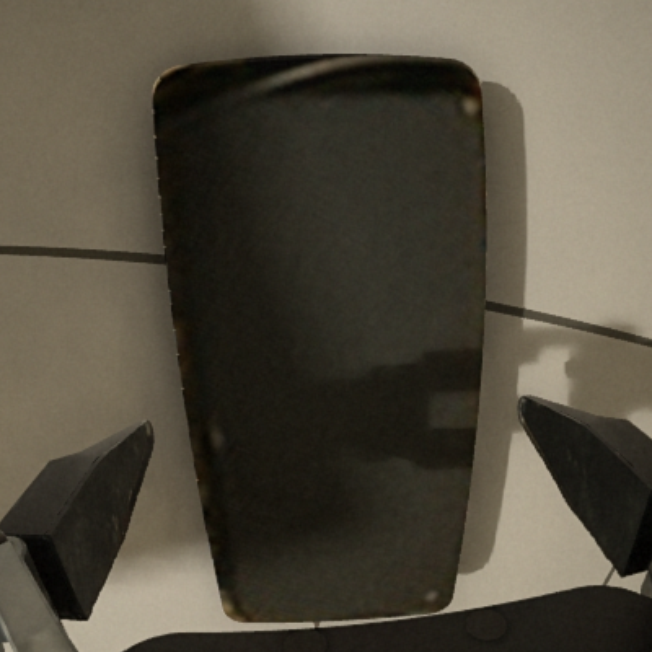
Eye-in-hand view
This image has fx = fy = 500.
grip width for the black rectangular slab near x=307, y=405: 3 in
